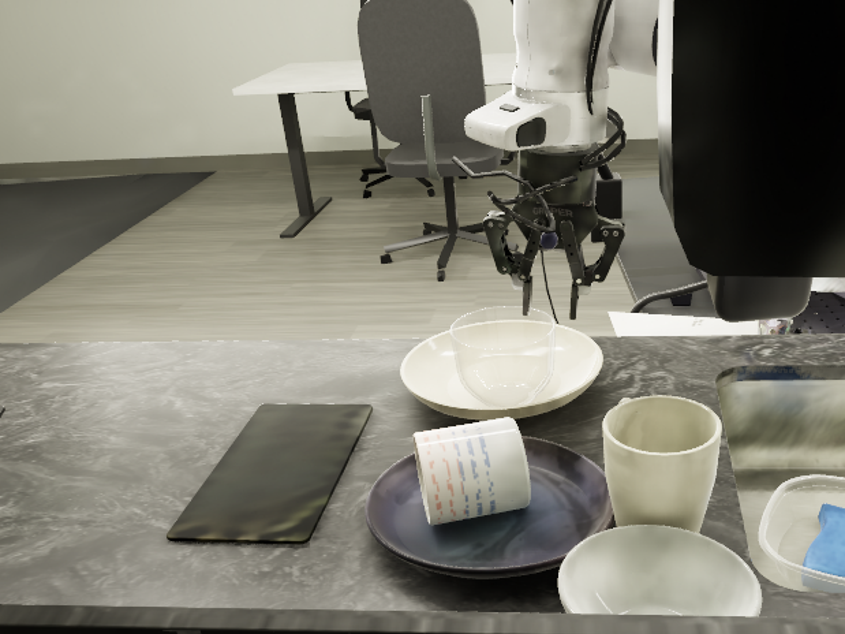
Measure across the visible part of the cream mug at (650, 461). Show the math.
Physical size ≈ 8.7 cm
Edge pixels: (605, 458), (716, 467)
Apparent size = √((716 − 605)² + (467 − 458)²) = 111 px
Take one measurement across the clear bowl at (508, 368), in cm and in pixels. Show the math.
Physical size ≈ 10.3 cm
Edge pixels: (454, 356), (553, 356)
Apparent size = 553 − 454 = 99 px
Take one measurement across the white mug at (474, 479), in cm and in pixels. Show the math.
Physical size ≈ 7.9 cm
Edge pixels: (465, 425), (480, 516)
Apparent size = √((480 − 465)² + (516 − 425)²) = 92 px
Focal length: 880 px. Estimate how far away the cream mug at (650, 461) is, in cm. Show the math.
Depth = focal length × physical size / apparent size = 880 × 8.7 / 111 = 69.0 cm
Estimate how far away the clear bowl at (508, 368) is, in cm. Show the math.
Depth = focal length × physical size / apparent size = 880 × 10.3 / 99 = 91.6 cm
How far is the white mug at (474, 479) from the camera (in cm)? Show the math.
Depth = focal length × physical size / apparent size = 880 × 7.9 / 92 = 75.6 cm
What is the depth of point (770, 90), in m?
0.377
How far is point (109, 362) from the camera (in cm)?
113.0
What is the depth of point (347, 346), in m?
1.132
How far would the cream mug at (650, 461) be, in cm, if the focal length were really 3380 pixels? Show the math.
Depth = focal length × physical size / apparent size = 3380 × 8.7 / 111 = 264.9 cm
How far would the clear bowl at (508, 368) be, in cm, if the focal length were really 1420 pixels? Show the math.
Depth = focal length × physical size / apparent size = 1420 × 10.3 / 99 = 147.7 cm
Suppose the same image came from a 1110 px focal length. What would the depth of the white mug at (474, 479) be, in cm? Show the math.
Depth = focal length × physical size / apparent size = 1110 × 7.9 / 92 = 95.3 cm
